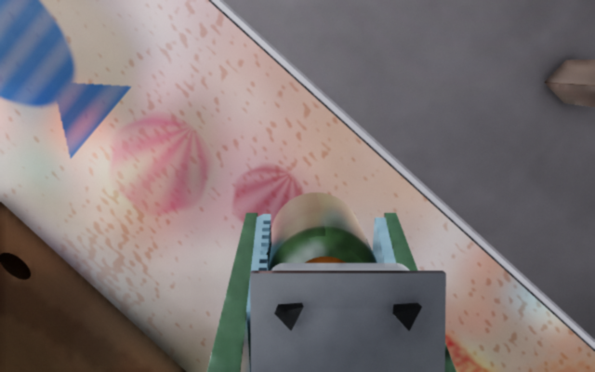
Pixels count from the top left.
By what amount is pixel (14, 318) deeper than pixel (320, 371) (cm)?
15.2
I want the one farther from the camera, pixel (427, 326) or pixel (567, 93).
pixel (567, 93)
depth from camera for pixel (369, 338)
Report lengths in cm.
8.9
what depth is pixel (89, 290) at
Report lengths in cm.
30.1
